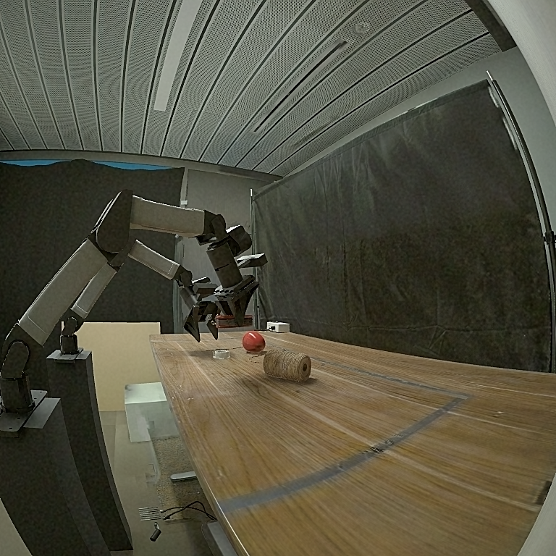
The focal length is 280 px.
gripper opening for the twine roll located at (298, 368): 6.6 cm
the twine roll located at (298, 368) end-to-end length: 11.6 cm
the red rounded toy est. width: 7.8 cm
more remote of the red rounded toy and the twine roll located at (298, 368): the red rounded toy
